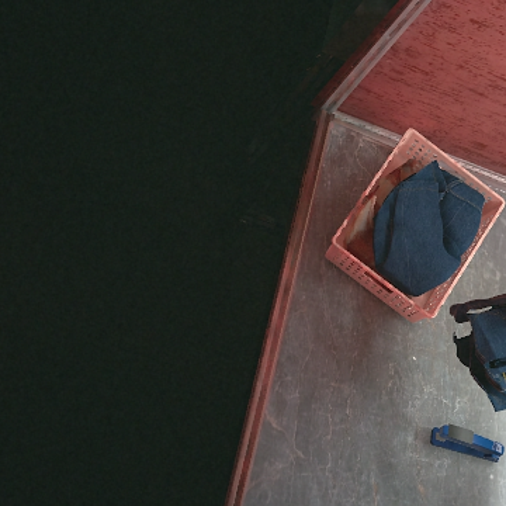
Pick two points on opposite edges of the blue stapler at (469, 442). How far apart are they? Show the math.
Real size ≈ 15.4 cm
Edge pixels: (431, 431), (504, 452)
Apparent size = √((504 − 431)² + (452 − 431)²) = 76 px
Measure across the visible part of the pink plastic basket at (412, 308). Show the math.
Real size ≈ 26.6 cm
Edge pixels: (364, 192), (467, 263)
Apparent size = √((467 − 364)² + (263 − 192)²) = 125 px
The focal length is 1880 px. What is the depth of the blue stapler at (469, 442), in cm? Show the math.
Distance from the camera = focal length × real size ÷ apparent size = 1880 × 15.4 ÷ 76 = 380.9 cm
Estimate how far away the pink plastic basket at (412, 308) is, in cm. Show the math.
Distance from the camera = focal length × real size ÷ apparent size = 1880 × 26.6 ÷ 125 = 400.1 cm
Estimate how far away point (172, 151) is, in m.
4.63
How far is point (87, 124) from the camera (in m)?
4.56
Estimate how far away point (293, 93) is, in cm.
427.1
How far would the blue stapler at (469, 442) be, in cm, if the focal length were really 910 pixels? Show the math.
Distance from the camera = focal length × real size ÷ apparent size = 910 × 15.4 ÷ 76 = 184.4 cm
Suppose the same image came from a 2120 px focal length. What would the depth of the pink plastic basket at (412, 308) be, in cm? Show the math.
Distance from the camera = focal length × real size ÷ apparent size = 2120 × 26.6 ÷ 125 = 451.1 cm
